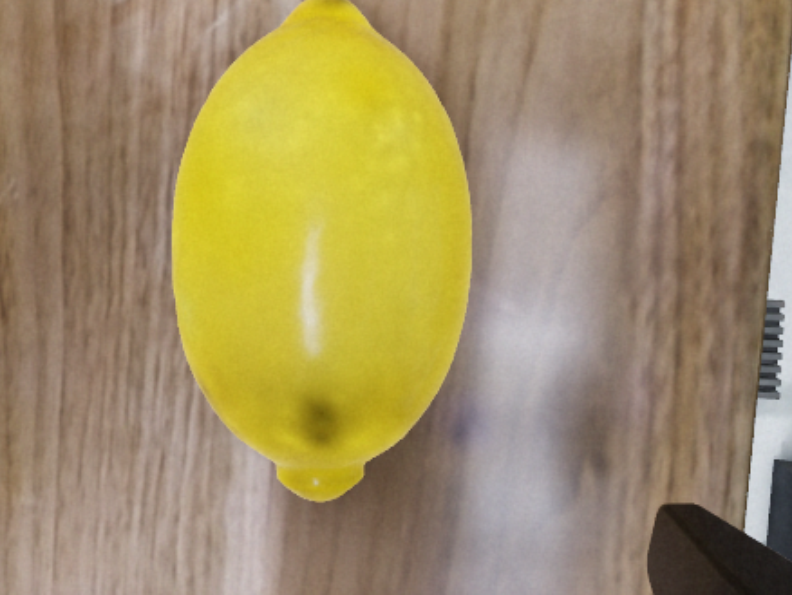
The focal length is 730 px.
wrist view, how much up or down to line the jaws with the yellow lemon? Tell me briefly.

Nudge it 0.2 inches up.

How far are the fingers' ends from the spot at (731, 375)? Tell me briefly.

Looks like 4.7 inches.

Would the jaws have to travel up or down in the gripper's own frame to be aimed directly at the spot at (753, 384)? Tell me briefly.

It's down in the gripper's frame.

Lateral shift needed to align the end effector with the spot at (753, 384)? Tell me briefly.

Something like 3.7 inches right.

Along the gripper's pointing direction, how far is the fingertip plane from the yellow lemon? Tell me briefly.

Something like 1.6 inches.

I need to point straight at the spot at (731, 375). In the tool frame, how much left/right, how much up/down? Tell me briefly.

Go 3.6 inches right and 1.2 inches down.

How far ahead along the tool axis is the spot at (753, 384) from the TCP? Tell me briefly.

Still 2.9 inches.

